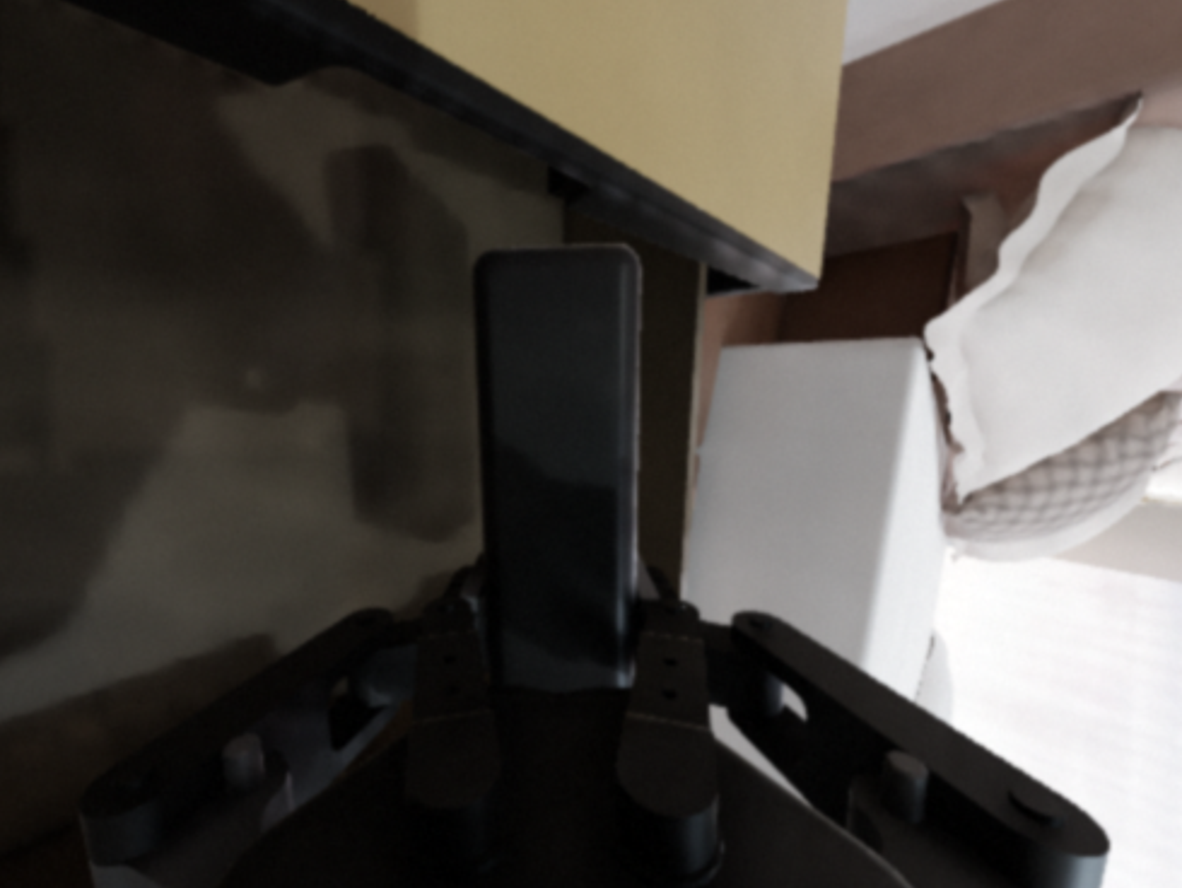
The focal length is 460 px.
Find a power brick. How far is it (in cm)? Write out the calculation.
Location: (536, 389)
Edge pixels: (480, 468), (636, 468)
Apparent span = 636 − 480 = 156 px
Actual span ≈ 3.8 cm
Depth = focal length × actual span / apparent span = 460 × 3.8 / 156 = 11.2 cm
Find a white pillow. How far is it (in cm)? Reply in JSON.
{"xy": [1142, 232], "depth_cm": 41.6}
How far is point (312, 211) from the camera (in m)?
0.222
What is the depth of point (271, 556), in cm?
22.7
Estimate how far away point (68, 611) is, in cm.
17.7
